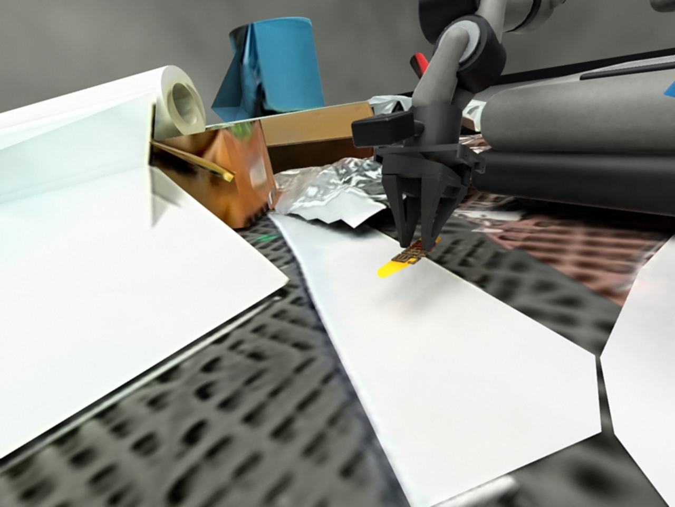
Distance of the yellow strip located at x=410, y=253 relative to point x=468, y=359? 0.125 m
I need to know: is the yellow strip located at x=410, y=253 nearer the camera than point x=238, y=212 is? yes
How far away from the viewer does point x=65, y=414 sit? 0.316 m
Check whether the distance from the camera to point x=439, y=118 is below 0.7 m. yes
Tell me the distance from the viewpoint to point x=468, y=359. 0.312 m
Compare the depth of point x=213, y=154 and point x=368, y=353; which is closer to the camera? point x=368, y=353
Distance between point x=238, y=212 and point x=65, y=414 please 0.478 m
Give an estimate of the distance between point x=213, y=154 and point x=520, y=454. 0.659 m
